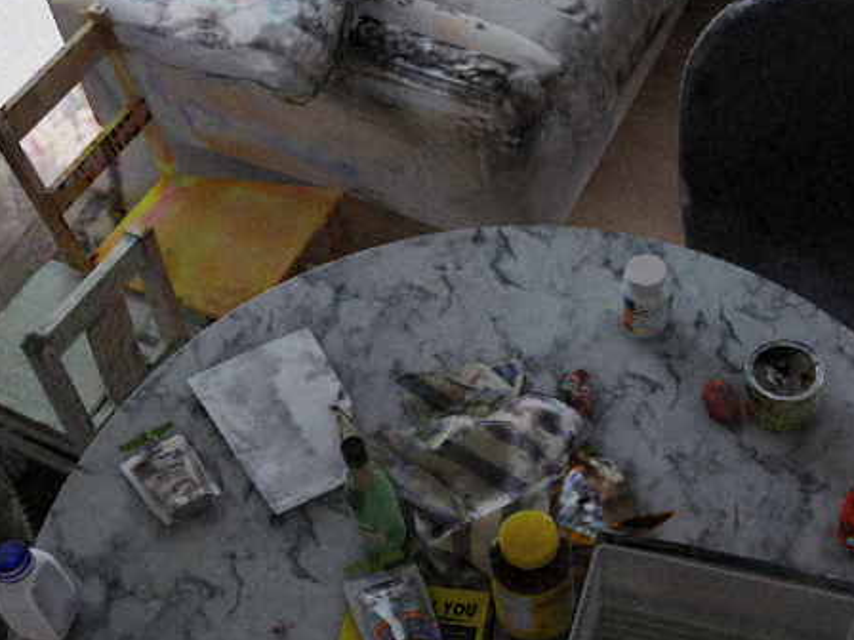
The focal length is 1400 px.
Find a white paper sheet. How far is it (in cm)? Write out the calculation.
Position in the image: (279, 395)
Endpoints: (232, 449), (343, 387)
Size in pixels = √((343 - 232)² + (449 - 387)²) = 127 px
Physical size ≈ 14.1 cm
Distance from the camera = focal length × physical size / size in pixels = 1400 × 14.1 / 127 = 155.4 cm
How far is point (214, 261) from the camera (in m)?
2.393
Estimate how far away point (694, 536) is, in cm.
149.0
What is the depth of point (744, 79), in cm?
197.0
